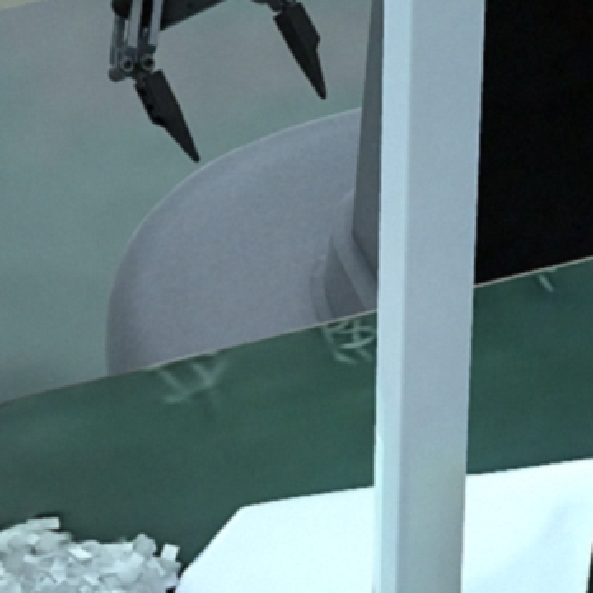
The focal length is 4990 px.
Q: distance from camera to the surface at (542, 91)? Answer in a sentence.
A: From where the picture was taken, the surface at (542, 91) is about 11.6 ft away.
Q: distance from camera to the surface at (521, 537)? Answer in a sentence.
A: From where the picture was taken, the surface at (521, 537) is about 9.9 ft away.
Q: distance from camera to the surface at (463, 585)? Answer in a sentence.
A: From where the picture was taken, the surface at (463, 585) is about 9.9 ft away.
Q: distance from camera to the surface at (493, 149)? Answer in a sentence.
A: From where the picture was taken, the surface at (493, 149) is about 11.7 ft away.
